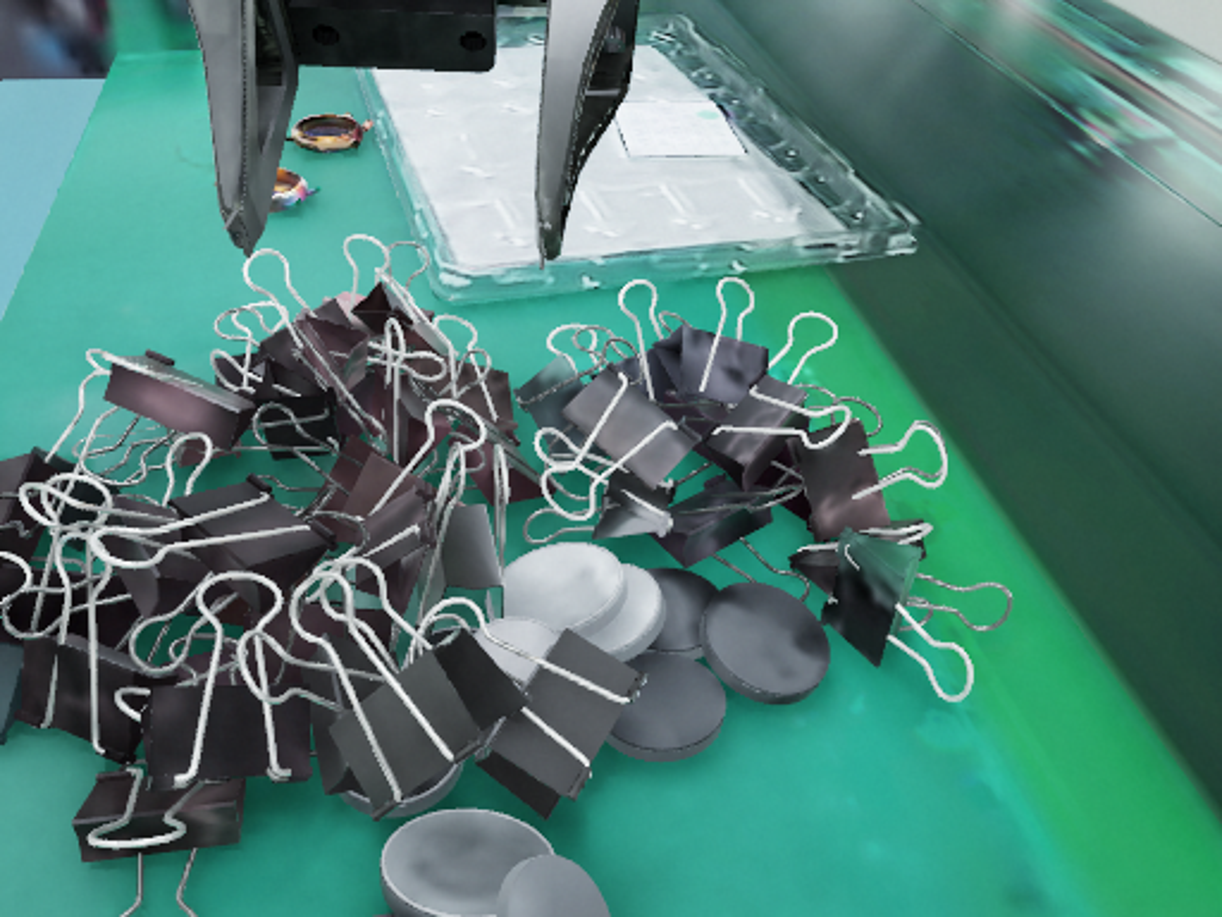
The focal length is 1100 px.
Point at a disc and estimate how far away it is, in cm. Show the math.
Pixel: (745, 622)
Edges: (704, 613), (825, 673)
Apparent size = √((825 − 704)² + (673 − 613)²) = 135 px
Real size ≈ 4.2 cm
Depth = focal length × real size ÷ apparent size = 1100 × 4.2 ÷ 135 = 34.2 cm
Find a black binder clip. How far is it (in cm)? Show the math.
Pixel: (445, 700)
Edges: (320, 570), (456, 763)
Apparent size = √((456 − 320)² + (763 − 570)²) = 236 px
Real size ≈ 5.9 cm
Depth = focal length × real size ÷ apparent size = 1100 × 5.9 ÷ 236 = 27.5 cm
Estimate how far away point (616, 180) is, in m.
0.610
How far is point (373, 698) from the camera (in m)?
0.276
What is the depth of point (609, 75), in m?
0.266
